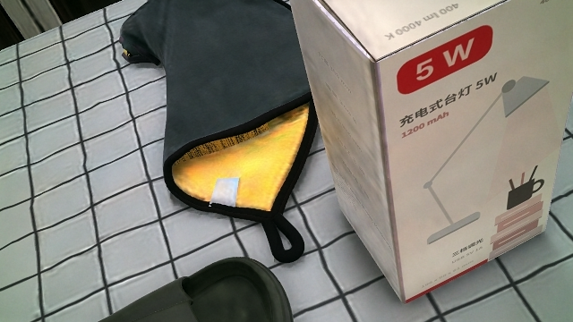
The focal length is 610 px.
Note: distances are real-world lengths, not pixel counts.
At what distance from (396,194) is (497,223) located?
3.64 inches

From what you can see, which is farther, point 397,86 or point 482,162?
point 482,162

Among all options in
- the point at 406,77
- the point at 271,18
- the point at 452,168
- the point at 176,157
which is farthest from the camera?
the point at 271,18

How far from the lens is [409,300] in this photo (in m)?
0.361

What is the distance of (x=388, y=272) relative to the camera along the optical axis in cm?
36.0

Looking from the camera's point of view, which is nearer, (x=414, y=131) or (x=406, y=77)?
(x=406, y=77)

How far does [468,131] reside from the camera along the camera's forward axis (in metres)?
0.269

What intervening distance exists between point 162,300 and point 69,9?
2.138 feet

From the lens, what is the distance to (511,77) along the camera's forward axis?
0.255 meters

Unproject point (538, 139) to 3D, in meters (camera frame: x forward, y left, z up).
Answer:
(0.299, -0.123, 0.010)

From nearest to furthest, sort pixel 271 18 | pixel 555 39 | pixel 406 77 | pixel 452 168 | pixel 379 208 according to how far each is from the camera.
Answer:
pixel 406 77 → pixel 555 39 → pixel 452 168 → pixel 379 208 → pixel 271 18

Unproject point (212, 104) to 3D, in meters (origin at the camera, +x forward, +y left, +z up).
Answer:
(0.473, 0.057, 0.044)

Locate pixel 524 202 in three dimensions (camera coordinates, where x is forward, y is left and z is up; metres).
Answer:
(0.337, -0.131, -0.023)

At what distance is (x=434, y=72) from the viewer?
0.233 m

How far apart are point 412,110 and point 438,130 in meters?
0.023

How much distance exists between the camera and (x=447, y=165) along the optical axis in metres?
0.280

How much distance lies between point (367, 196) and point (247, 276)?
10.5 centimetres

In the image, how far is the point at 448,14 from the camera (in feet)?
0.729

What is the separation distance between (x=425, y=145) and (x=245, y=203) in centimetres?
19.1

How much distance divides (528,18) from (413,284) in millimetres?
171

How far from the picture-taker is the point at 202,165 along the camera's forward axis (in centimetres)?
45.3

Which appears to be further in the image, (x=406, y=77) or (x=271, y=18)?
(x=271, y=18)

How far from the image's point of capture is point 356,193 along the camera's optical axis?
34.3 cm
